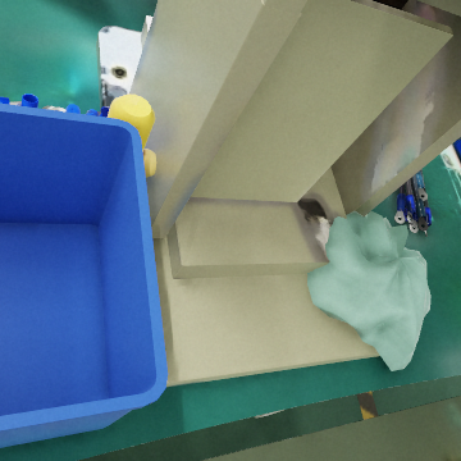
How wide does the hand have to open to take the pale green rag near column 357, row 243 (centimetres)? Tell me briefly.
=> The pale green rag near column 357, row 243 measures 11.8 cm across.
